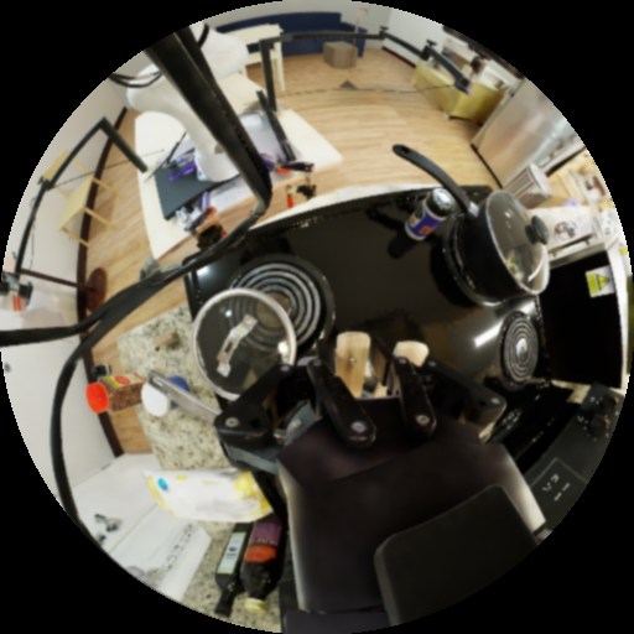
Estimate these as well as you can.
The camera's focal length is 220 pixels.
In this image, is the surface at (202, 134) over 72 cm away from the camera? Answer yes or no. no
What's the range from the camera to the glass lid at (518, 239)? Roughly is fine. 24 cm
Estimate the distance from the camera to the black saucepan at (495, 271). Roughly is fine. 28 cm
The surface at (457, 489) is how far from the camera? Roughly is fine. 3 cm
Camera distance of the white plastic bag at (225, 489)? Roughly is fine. 30 cm
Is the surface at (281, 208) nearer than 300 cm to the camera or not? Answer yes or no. yes
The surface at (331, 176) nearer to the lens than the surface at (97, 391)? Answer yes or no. no
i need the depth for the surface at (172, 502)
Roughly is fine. 29 cm
